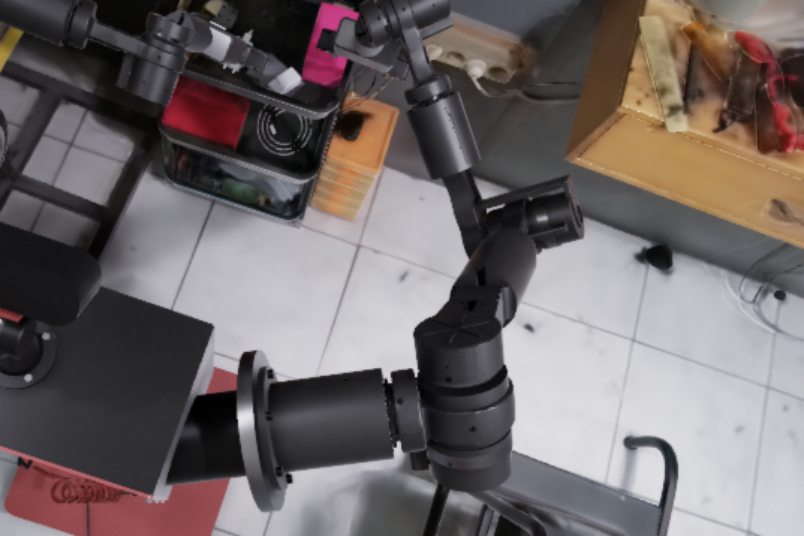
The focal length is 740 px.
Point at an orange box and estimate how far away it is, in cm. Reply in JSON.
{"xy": [351, 159], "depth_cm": 170.6}
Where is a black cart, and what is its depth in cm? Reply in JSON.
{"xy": [250, 165], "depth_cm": 161.2}
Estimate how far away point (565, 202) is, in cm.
92.4
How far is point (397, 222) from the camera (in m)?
2.005
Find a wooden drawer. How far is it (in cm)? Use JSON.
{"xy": [789, 216], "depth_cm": 117.4}
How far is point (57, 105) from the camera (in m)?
1.949
